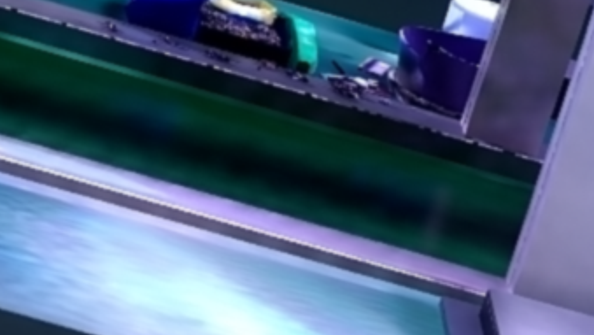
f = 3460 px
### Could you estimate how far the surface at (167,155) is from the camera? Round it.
Close to 11 ft.

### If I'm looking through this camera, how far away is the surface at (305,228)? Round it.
About 10 ft.

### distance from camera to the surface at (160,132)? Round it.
About 11 ft.

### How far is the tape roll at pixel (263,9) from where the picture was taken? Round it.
12 ft.

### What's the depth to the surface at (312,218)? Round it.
I'd estimate 11 ft.

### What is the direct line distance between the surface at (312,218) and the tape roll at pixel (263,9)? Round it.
About 2 ft apart.

